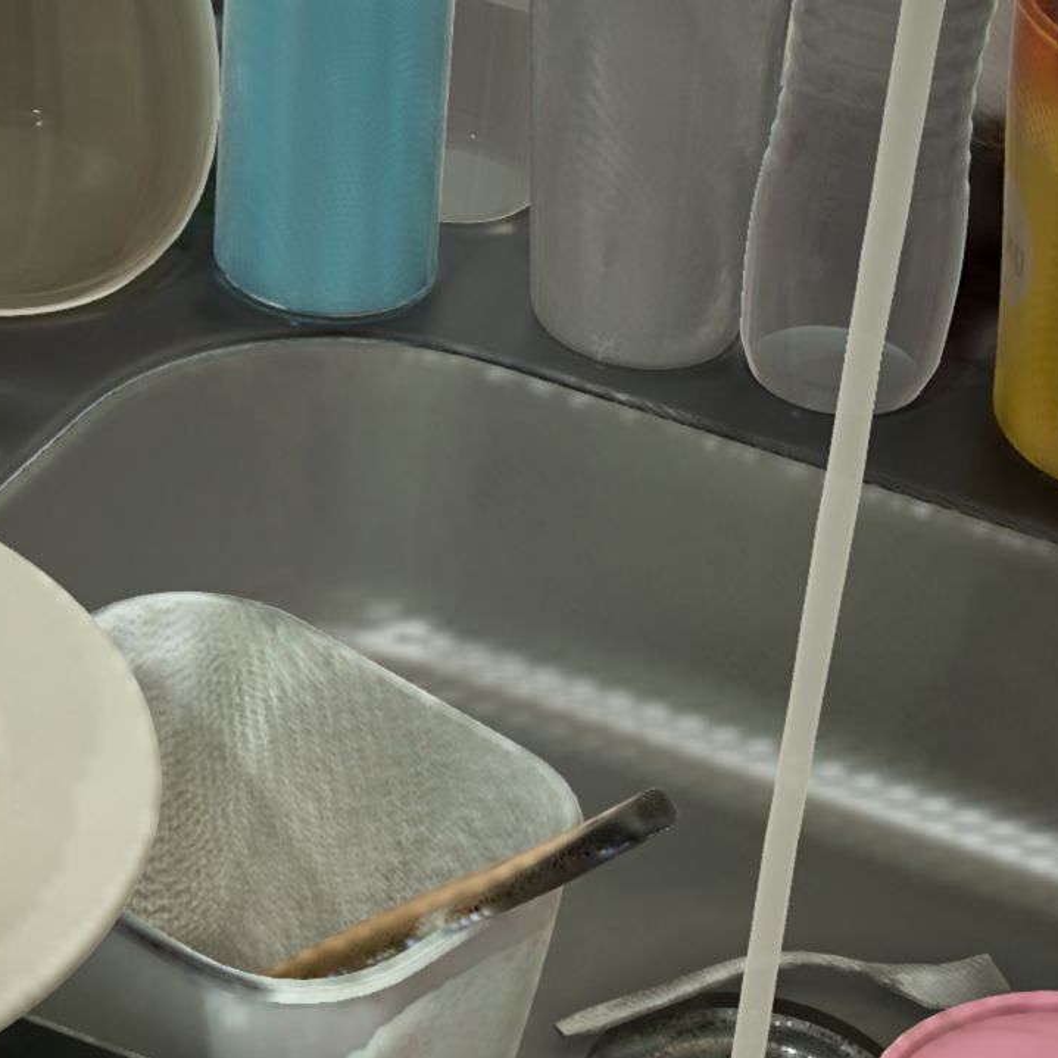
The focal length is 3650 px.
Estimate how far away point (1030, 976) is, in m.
0.990
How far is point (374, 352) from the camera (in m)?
1.025
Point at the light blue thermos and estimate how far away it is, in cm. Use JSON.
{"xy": [330, 190], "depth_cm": 100.2}
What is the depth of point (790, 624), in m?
1.022
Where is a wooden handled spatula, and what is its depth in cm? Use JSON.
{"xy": [626, 835], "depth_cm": 75.3}
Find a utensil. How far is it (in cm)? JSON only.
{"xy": [971, 976], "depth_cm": 98.2}
